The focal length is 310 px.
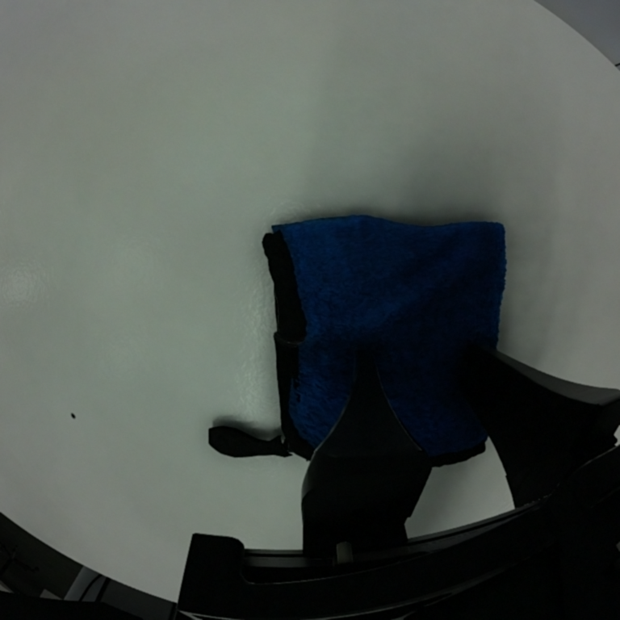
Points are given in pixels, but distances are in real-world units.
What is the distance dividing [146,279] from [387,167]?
115mm

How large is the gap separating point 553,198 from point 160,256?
0.20 m

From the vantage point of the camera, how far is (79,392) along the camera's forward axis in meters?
0.13

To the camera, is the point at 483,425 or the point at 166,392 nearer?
the point at 483,425

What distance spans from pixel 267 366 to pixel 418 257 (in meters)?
0.08

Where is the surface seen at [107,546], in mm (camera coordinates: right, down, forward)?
(-177, 207, 169)

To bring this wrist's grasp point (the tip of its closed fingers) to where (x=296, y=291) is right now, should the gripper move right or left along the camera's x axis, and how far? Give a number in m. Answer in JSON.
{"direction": "left", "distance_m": 0.051}

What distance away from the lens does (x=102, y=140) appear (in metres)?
0.11

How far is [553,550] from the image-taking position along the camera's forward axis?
25 mm

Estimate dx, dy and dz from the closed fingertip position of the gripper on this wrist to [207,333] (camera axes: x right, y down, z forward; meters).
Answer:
(-0.090, -0.013, 0.007)

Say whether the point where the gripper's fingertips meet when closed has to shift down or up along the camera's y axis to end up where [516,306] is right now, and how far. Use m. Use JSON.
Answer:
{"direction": "up", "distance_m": 0.025}

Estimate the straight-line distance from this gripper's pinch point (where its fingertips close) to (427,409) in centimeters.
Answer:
2.2

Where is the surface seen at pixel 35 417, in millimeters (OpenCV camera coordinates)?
(-186, 73, 139)

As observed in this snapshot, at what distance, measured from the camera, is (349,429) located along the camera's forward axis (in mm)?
63

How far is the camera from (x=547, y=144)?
0.11 m

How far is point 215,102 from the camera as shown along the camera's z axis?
10.6 cm

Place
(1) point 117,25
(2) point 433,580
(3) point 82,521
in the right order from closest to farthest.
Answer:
(2) point 433,580 → (1) point 117,25 → (3) point 82,521

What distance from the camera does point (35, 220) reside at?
4.45 inches

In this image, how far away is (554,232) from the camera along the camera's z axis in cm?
12.1

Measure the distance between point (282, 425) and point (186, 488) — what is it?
0.277ft

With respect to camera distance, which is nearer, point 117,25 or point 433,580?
point 433,580

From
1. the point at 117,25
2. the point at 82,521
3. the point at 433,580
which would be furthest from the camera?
the point at 82,521

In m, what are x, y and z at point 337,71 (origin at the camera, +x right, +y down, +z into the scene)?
(0.012, -0.103, 0.104)

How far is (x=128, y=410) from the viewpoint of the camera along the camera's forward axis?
0.448 ft

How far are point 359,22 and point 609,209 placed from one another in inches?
7.04

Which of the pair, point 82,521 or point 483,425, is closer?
point 483,425

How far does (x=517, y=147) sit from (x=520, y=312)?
83mm
